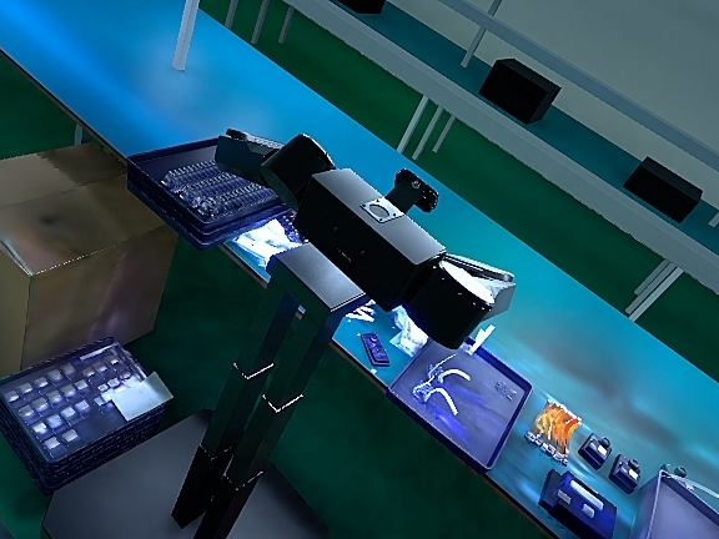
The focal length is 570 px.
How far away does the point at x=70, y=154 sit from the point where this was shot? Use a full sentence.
Seen from the camera, the point at x=70, y=154 lies at a depth of 1.97 meters.

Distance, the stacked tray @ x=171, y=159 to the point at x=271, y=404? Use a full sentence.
The stacked tray @ x=171, y=159 and the point at x=271, y=404 are 0.90 meters apart.

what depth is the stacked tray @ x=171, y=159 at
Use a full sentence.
The distance from the camera to the stacked tray @ x=171, y=159 is 1.69 meters.

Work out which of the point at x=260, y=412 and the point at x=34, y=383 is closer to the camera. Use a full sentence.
Depth-wise, of the point at x=260, y=412 and the point at x=34, y=383, the nearer is the point at x=260, y=412.

